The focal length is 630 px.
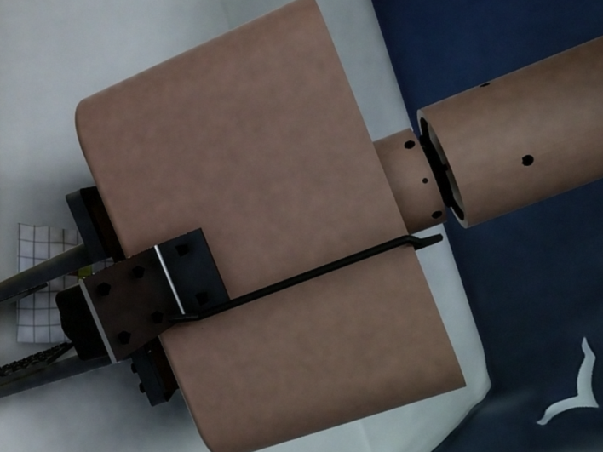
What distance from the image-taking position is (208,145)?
212 mm

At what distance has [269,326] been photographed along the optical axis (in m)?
0.218

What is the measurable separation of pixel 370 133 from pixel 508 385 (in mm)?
240

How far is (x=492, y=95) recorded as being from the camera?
0.214 metres

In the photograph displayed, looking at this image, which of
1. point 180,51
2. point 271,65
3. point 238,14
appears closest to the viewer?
point 271,65

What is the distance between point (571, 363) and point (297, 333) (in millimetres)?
353

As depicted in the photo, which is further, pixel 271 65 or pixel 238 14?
pixel 238 14

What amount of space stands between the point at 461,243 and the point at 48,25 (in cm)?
37.7

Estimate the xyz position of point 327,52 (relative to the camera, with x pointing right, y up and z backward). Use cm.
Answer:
(0.8, 5.7, -20.4)

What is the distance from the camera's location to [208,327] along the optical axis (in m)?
0.220

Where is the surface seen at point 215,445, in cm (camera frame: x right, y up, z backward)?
(-3.1, -7.9, -22.8)

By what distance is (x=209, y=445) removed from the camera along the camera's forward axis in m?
0.228

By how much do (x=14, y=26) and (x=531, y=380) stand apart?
0.451 metres

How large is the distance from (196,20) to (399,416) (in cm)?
31.2

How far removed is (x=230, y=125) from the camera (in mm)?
210

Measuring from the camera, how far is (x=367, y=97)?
20.34 inches

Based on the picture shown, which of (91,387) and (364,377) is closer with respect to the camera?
(364,377)

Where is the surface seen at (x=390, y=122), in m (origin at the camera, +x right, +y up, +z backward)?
(0.074, 0.088, -0.532)

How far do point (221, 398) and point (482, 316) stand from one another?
1.253 feet

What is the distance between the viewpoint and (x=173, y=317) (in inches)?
8.27

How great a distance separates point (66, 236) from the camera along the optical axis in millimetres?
316

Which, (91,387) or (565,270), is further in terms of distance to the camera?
(565,270)

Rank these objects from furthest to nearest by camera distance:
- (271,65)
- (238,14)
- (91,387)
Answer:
1. (238,14)
2. (91,387)
3. (271,65)
